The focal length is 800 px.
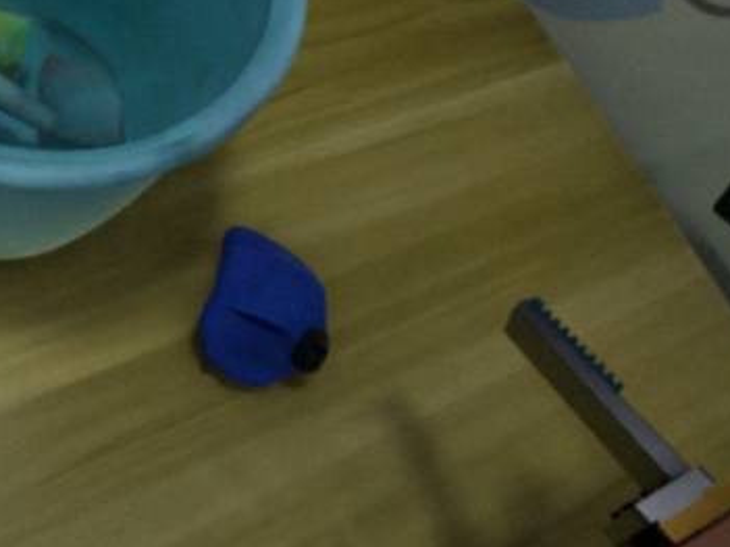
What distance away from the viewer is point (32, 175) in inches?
9.15

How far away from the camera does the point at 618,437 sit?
0.324 meters

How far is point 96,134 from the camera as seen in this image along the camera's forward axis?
39.0 centimetres

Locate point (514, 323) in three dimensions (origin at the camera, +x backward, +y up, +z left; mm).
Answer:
(-342, -16, -48)

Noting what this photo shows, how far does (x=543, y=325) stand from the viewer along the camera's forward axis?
0.332 meters

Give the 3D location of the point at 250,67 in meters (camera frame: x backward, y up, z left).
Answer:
(-0.292, 0.077, 0.044)

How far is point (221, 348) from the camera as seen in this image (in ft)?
1.341

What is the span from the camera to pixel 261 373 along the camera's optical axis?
0.426 m

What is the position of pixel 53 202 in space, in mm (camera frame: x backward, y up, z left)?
(-283, 26, 118)

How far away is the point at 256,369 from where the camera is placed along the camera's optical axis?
42.4cm

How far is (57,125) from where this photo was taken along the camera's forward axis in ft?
1.266

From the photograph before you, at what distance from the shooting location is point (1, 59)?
376 millimetres
